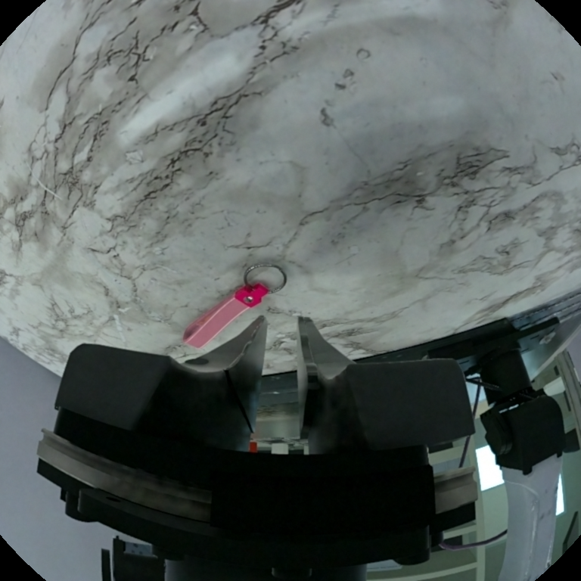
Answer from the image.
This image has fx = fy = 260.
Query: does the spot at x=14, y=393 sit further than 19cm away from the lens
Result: yes
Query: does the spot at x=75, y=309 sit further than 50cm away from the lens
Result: no
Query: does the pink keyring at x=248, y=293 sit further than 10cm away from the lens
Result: yes
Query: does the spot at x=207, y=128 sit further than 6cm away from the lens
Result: yes
